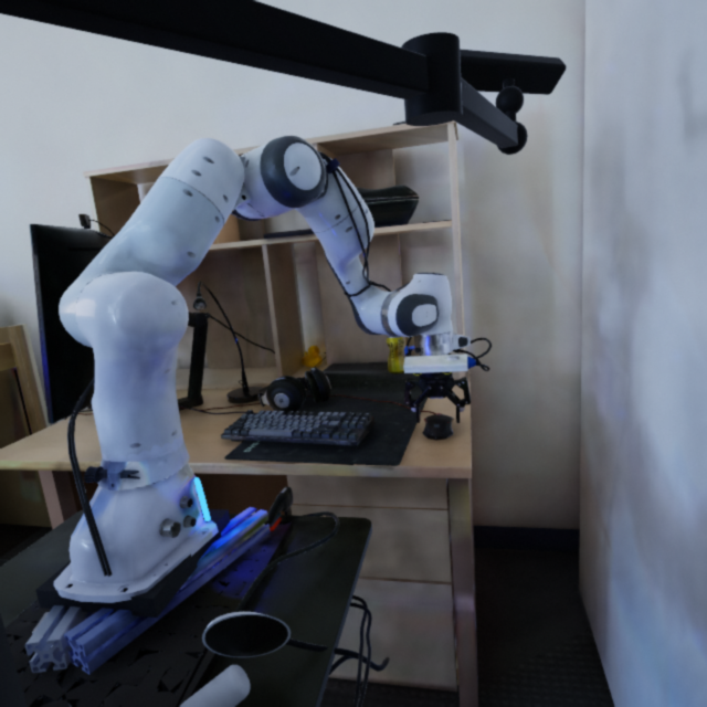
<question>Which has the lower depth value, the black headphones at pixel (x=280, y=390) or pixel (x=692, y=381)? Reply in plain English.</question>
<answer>Pretty sure it's pixel (x=692, y=381).</answer>
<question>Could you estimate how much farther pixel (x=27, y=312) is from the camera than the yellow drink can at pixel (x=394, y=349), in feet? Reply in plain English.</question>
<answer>Looks like 1.9 feet.</answer>
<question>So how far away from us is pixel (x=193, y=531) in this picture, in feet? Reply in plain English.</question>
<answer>Estimated at 2.3 feet.</answer>
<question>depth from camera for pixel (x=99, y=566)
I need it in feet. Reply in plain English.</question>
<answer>About 2.0 feet from the camera.</answer>
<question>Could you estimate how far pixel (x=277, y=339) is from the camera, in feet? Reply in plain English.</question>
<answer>The camera is 5.3 feet from pixel (x=277, y=339).</answer>
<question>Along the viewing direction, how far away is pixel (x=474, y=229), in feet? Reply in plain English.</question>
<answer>Close to 5.5 feet.</answer>
